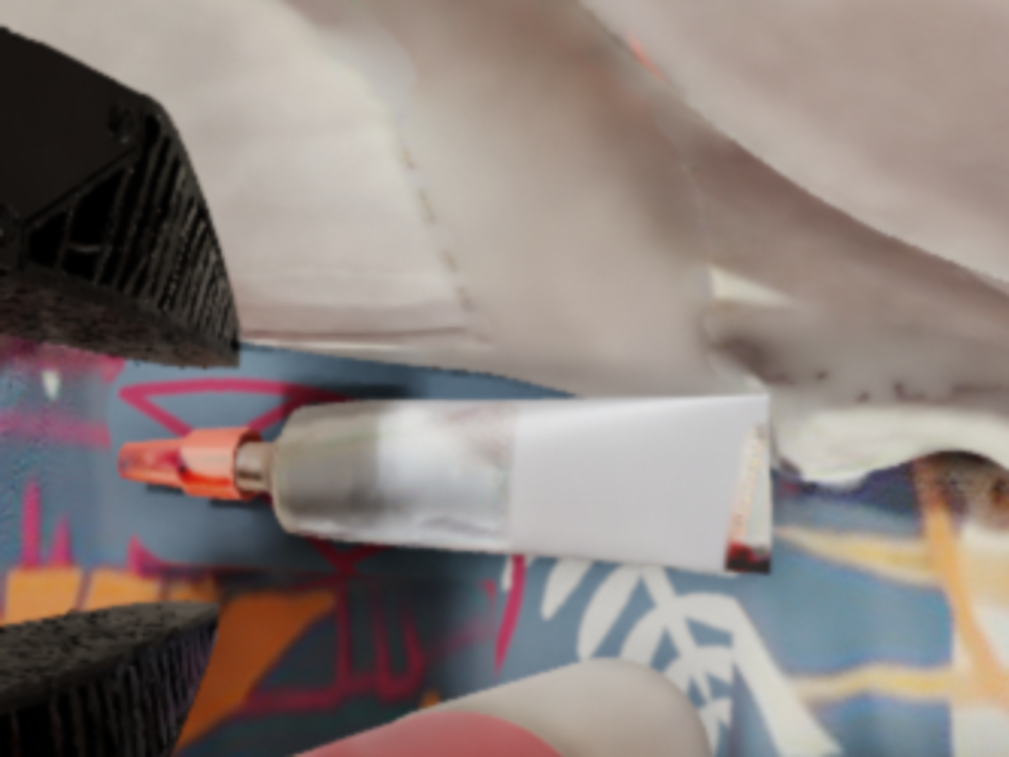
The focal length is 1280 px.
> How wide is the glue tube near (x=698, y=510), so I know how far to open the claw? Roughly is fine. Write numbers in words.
Three centimetres.
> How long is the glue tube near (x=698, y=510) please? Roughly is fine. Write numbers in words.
Ten centimetres.
